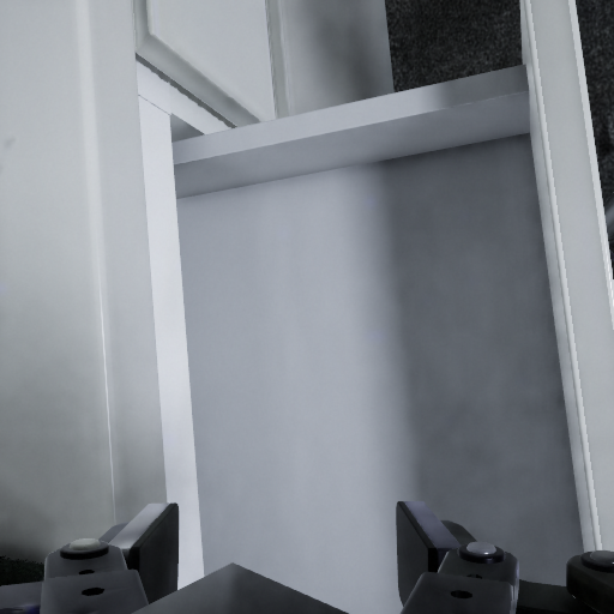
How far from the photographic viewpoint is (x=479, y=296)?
0.39 metres

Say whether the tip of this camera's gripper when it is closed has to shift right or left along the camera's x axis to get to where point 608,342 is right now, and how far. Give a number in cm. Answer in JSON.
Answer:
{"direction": "right", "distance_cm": 11.5}

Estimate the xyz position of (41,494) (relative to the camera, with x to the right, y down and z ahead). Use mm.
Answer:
(-100, 70, 247)

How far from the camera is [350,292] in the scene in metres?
0.41

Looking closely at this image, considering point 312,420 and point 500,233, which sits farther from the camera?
point 312,420

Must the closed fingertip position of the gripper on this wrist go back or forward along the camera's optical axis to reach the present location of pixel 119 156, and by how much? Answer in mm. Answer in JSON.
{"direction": "forward", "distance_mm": 110}

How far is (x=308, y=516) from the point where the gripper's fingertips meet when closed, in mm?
267

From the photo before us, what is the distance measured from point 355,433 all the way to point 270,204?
157 millimetres

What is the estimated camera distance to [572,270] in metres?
0.25

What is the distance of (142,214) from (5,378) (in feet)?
0.28

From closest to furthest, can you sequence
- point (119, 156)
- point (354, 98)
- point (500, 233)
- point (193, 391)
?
point (119, 156), point (500, 233), point (193, 391), point (354, 98)

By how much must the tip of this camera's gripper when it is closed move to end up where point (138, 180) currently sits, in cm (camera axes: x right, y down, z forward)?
(-6.7, -10.9, 12.1)

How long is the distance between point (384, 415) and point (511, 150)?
174 mm

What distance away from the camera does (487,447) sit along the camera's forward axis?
0.38m

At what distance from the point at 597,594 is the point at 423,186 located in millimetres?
326

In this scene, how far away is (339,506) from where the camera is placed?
40.6cm

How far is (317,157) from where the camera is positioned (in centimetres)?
39.2

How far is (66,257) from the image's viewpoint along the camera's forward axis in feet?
0.82

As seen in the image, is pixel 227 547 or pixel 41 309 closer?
pixel 41 309

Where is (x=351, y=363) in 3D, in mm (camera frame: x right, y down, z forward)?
(28, 35, 408)

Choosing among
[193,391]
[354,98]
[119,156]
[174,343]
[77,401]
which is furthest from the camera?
[354,98]

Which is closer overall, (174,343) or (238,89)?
(174,343)

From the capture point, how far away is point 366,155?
396 millimetres

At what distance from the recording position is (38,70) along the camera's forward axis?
0.26 meters

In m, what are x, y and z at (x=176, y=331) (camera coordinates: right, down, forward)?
(-0.067, 0.013, 0.340)

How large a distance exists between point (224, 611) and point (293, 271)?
1.320 ft

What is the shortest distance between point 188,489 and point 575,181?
22.9 centimetres
